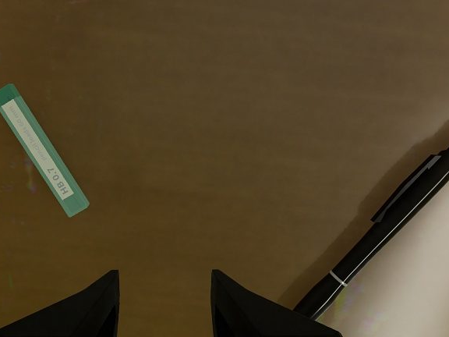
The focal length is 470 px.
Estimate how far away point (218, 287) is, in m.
0.156
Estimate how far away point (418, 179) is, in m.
0.214
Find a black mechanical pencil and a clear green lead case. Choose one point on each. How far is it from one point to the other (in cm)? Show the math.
Black mechanical pencil: pixel (397, 207), depth ≈ 21.5 cm
Clear green lead case: pixel (64, 188), depth ≈ 21.7 cm
Gap across the image ≈ 15.3 cm
Depth gap = 21.7 - 21.5 = 0.2 cm
Distance = sqrt(gap across the image^2 + depth gap^2) = sqrt(15.3^2 + 0.2^2) = 15.3 cm
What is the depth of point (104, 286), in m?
0.149
